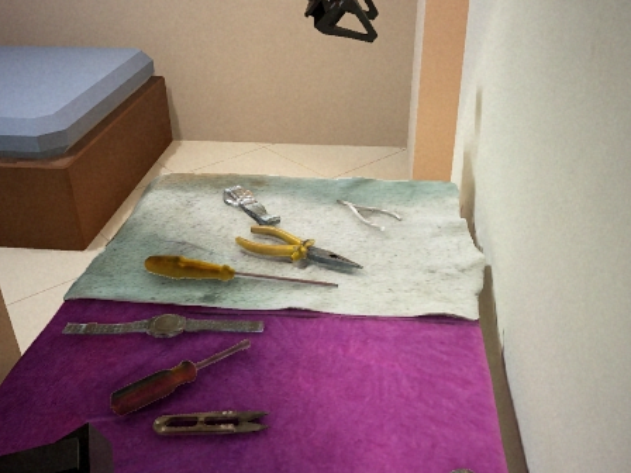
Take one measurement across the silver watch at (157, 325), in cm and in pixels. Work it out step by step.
Physical size ≈ 20.0 cm
Edge pixels: (66, 325), (263, 325)
Size in the image = 263 − 66 = 197 px
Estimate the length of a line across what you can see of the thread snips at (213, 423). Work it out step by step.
Physical size ≈ 8.1 cm
Edge pixels: (153, 423), (251, 423)
Size in the image = 251 − 153 = 98 px
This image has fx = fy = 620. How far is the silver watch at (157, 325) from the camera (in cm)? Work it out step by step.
Depth = focal length × physical size ÷ size in the image = 620 × 20.0 ÷ 197 = 62.9 cm
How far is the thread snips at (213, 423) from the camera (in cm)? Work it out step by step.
Depth = focal length × physical size ÷ size in the image = 620 × 8.1 ÷ 98 = 51.2 cm
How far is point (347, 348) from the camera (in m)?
0.598
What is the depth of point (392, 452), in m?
0.490
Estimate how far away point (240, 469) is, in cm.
47.8
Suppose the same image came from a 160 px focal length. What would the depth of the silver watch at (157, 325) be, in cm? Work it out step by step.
Depth = focal length × physical size ÷ size in the image = 160 × 20.0 ÷ 197 = 16.2 cm
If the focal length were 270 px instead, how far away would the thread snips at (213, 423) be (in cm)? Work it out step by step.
Depth = focal length × physical size ÷ size in the image = 270 × 8.1 ÷ 98 = 22.3 cm
